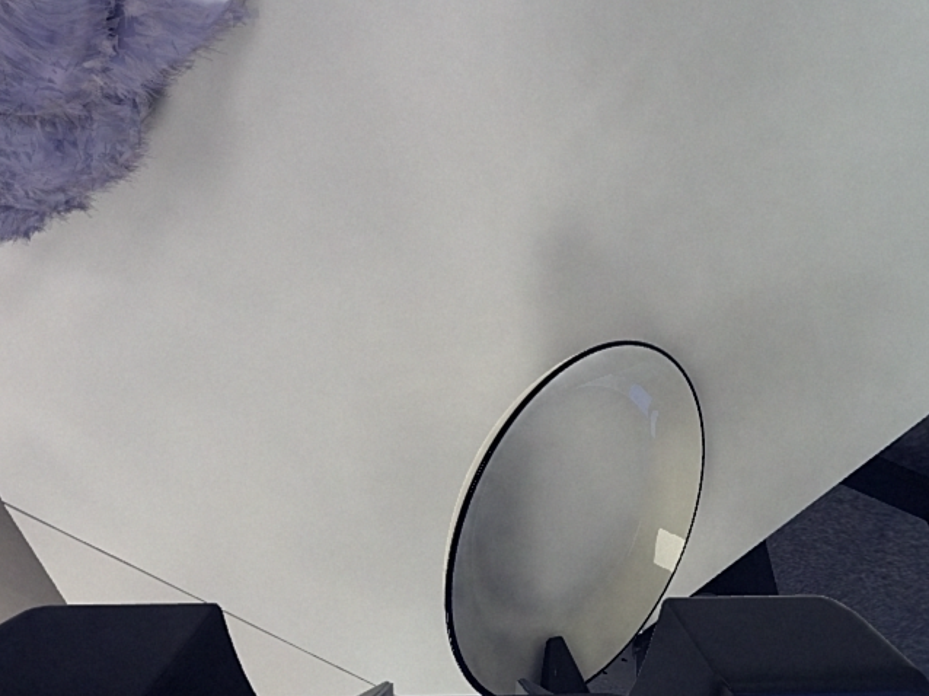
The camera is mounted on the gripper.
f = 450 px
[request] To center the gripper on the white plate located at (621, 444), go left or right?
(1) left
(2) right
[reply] 2
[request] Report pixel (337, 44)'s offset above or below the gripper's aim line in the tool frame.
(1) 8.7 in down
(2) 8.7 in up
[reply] 2
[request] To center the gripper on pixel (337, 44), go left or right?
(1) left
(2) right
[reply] 1
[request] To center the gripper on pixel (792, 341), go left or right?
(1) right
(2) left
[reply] 1
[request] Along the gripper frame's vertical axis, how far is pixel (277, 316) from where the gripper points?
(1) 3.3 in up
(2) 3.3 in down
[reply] 1
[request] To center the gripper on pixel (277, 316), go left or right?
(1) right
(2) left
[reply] 2
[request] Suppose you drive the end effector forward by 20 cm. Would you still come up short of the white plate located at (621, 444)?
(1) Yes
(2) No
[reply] 2
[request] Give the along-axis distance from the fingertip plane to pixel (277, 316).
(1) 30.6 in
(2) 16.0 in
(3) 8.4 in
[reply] 3
